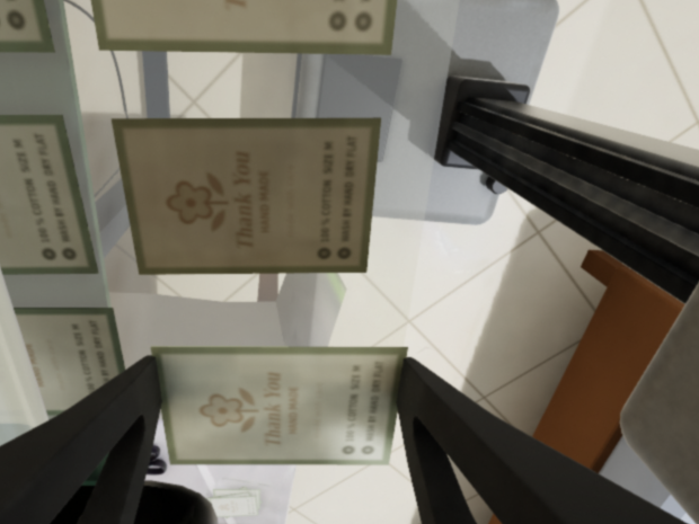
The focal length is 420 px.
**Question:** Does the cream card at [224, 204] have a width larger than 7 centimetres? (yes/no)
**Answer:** no

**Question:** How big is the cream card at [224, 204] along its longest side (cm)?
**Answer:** 6.4

